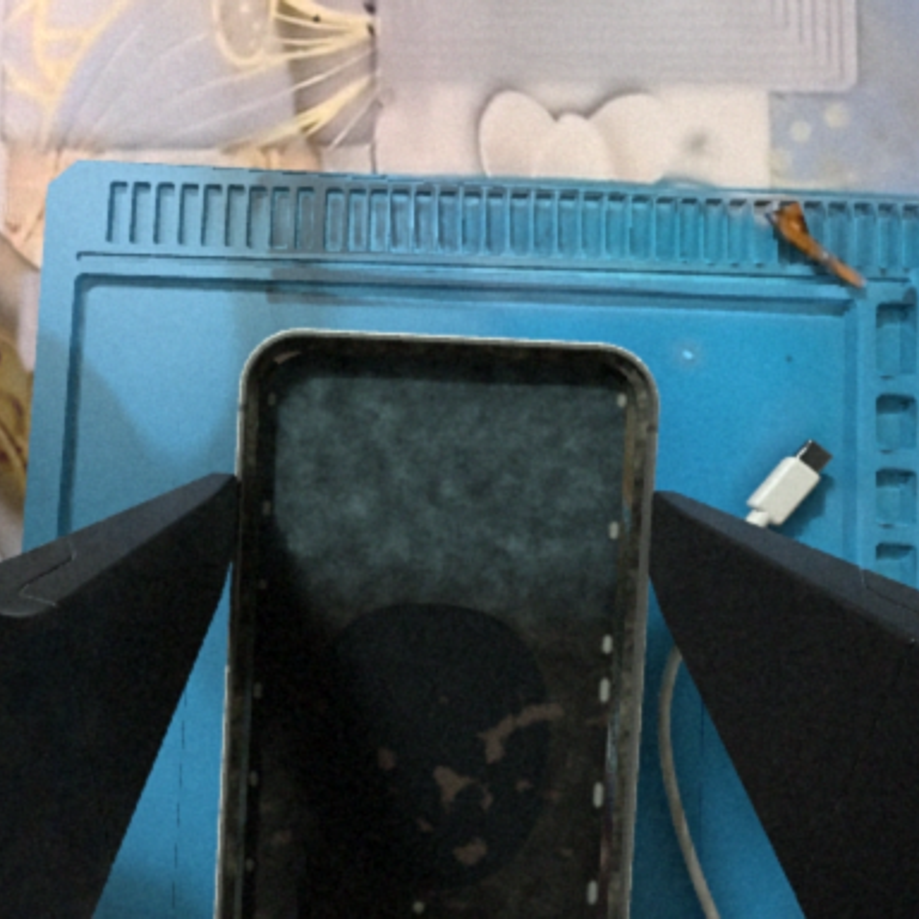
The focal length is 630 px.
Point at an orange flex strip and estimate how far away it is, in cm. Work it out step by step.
Location: (786, 223)
Edge pixels: (779, 208), (844, 282)
Size in the image = √((844 - 779)² + (282 - 208)²) = 98 px
Real size ≈ 2.5 cm
Depth = focal length × real size / size in the image = 630 × 2.5 / 98 = 16.1 cm
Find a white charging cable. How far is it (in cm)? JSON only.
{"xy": [786, 487], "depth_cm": 15.7}
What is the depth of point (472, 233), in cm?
17.0
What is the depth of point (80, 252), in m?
0.170
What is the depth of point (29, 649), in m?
0.056
